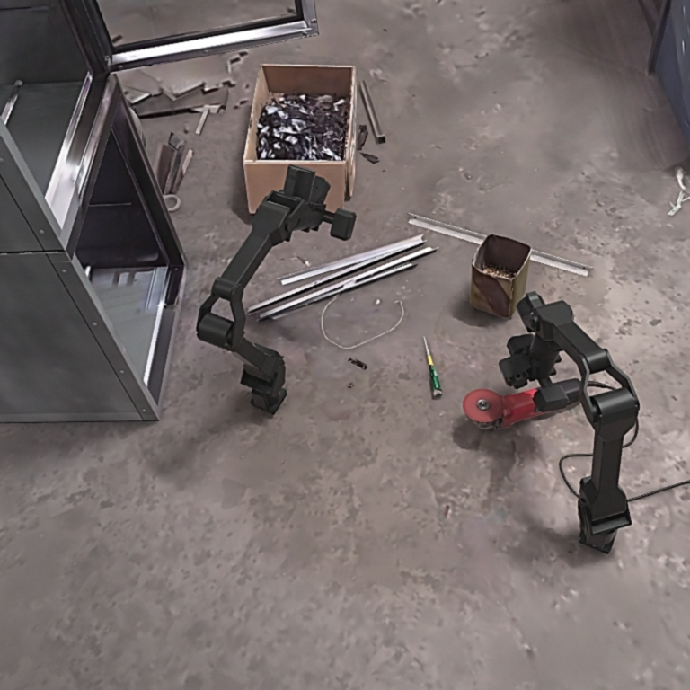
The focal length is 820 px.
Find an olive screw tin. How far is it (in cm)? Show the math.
Position in the image: (501, 302)
Edge pixels: (486, 311), (510, 239)
Apparent size = √((510 - 486)² + (311 - 239)²) = 76 px
Real size ≈ 18.2 cm
Depth = focal length · real size / apparent size = 820 · 18.2 / 76 = 196.4 cm
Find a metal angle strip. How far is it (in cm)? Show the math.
Position in the image: (353, 258)
Edge pixels: (281, 281), (421, 238)
Apparent size = √((421 - 281)² + (281 - 238)²) = 146 px
Real size ≈ 38.1 cm
Depth = focal length · real size / apparent size = 820 · 38.1 / 146 = 214.0 cm
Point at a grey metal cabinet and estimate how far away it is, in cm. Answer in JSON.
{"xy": [93, 364], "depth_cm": 171.7}
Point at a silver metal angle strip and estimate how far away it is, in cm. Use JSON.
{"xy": [465, 233], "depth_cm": 214.1}
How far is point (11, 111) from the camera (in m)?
1.621
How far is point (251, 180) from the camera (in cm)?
217.3
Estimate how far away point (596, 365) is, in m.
1.400
